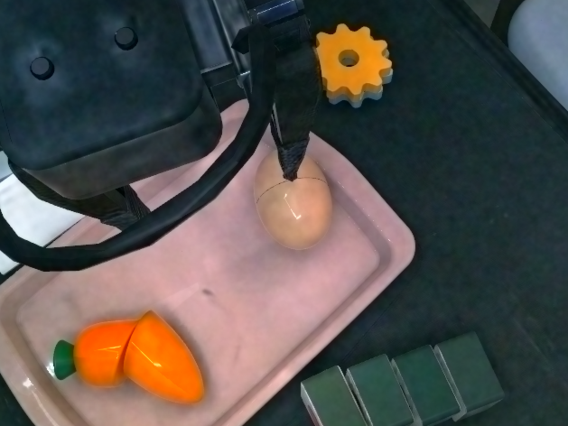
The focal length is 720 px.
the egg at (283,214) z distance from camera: 392mm
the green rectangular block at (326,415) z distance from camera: 348mm
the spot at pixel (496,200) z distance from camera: 437mm
